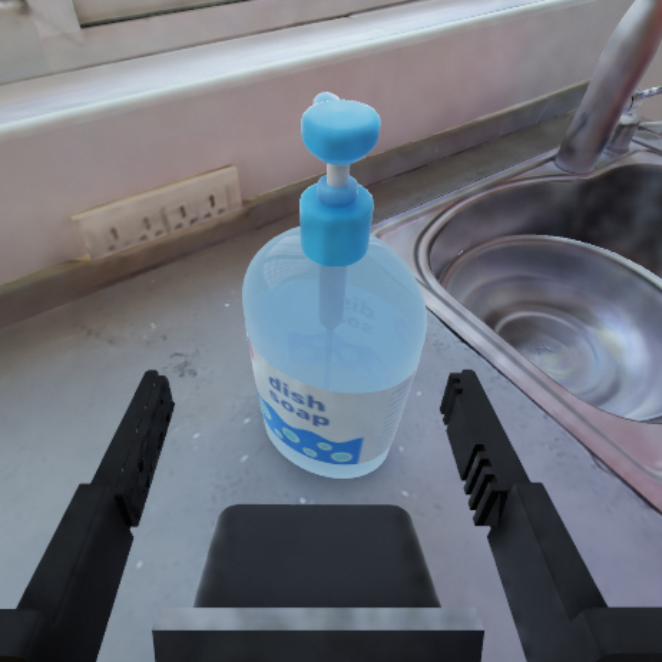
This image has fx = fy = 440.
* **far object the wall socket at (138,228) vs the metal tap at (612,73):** The metal tap.
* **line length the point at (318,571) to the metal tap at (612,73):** 73 centimeters.
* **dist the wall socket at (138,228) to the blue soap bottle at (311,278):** 33 centimeters.
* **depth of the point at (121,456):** 10 centimeters.
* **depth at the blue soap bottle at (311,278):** 22 centimeters.
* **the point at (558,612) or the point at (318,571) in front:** The point at (318,571).
